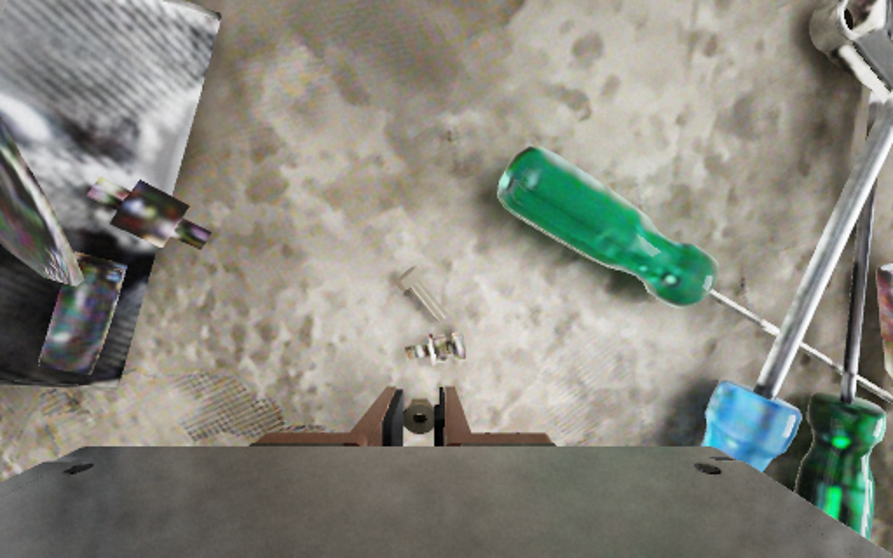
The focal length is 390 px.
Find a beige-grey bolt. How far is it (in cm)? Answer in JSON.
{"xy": [414, 278], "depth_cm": 16.5}
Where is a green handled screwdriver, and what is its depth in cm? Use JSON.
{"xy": [613, 220], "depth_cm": 14.9}
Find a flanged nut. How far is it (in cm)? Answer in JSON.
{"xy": [414, 407], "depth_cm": 15.9}
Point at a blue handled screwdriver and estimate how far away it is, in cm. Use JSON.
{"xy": [742, 429], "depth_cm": 16.3}
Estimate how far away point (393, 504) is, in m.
0.065
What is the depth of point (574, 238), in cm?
15.4
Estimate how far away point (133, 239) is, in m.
0.157
